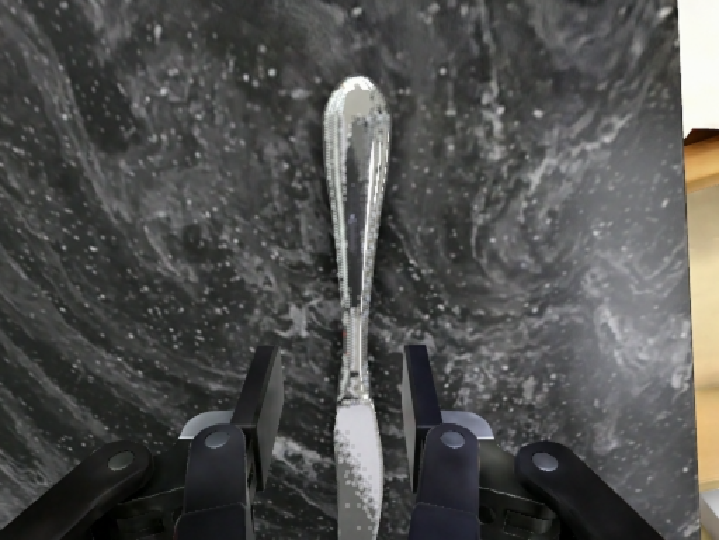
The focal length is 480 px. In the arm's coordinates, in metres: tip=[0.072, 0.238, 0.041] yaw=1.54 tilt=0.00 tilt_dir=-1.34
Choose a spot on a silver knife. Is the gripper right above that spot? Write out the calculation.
Silver knife: at (355, 232)
Where the gripper would land: (344, 334)
Error right in the picture ≈ 0.004 m
Error up in the picture ≈ 0.039 m
Picture right, in the arm's axes = (cos(yaw), sin(yaw)) = (cos(1.54), sin(1.54)) = (0.031, 1.000)
Picture up, in the arm's axes = (-sin(yaw), cos(yaw)) = (-1.000, 0.031)
Move = error right * picture right + error up * picture up = 0.004 * (0.031, 1.000) + 0.039 * (-1.000, 0.031) = (-0.039, 0.005) m
Goal = tip + move = (0.072, 0.238) + (-0.039, 0.005) = (0.033, 0.243) m
Distance to move = sqrt((-0.039)^2 + 0.005^2) = 0.039 m
Lined up (within 0.02 m)? 0.039 >= 0.02, so no
